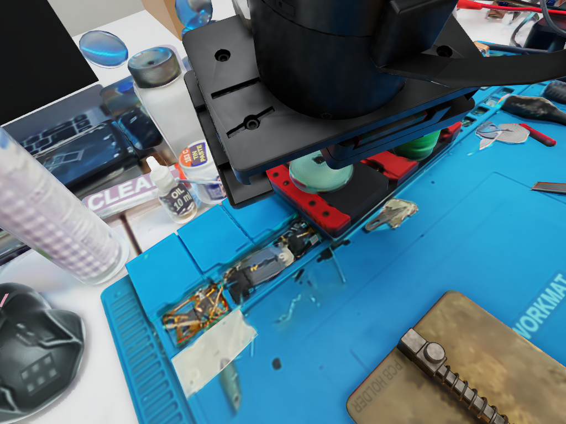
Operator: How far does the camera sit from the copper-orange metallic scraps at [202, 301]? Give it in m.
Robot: 0.180 metres
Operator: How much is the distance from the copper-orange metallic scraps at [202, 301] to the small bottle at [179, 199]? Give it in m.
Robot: 0.079 metres
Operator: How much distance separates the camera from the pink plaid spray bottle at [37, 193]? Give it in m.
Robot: 0.160 metres
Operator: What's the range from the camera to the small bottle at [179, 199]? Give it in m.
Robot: 0.218 metres
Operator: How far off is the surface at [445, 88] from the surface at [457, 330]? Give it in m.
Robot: 0.115 metres
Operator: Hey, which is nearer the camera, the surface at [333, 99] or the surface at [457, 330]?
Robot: the surface at [333, 99]
